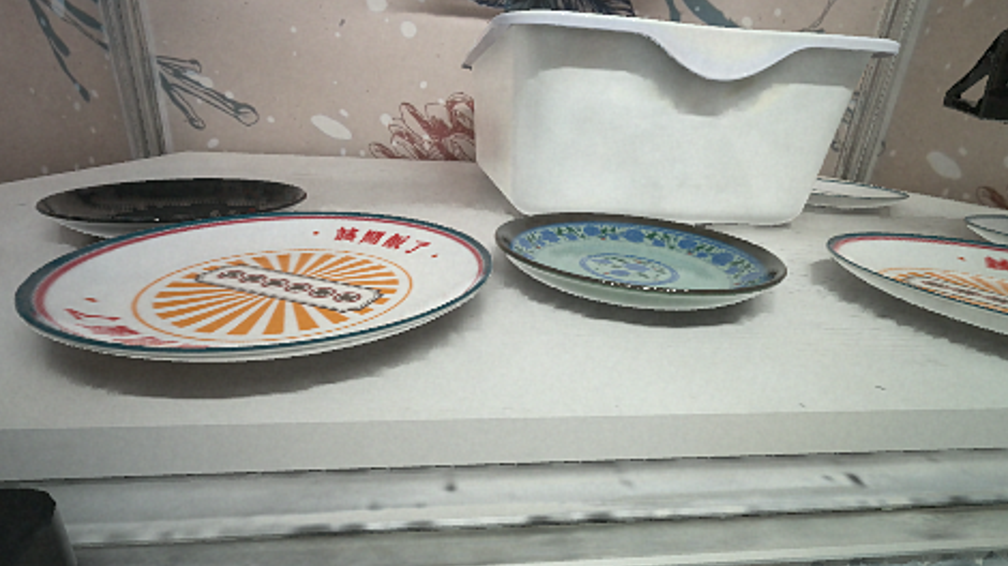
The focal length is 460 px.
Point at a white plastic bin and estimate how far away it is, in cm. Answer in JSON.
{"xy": [734, 123], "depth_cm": 35.2}
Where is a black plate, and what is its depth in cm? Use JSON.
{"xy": [230, 196], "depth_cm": 37.6}
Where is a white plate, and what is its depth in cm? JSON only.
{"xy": [256, 309], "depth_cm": 18.3}
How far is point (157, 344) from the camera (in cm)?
14.7
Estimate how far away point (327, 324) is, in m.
0.174
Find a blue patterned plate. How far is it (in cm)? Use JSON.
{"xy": [646, 260], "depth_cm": 27.9}
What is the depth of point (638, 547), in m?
0.096
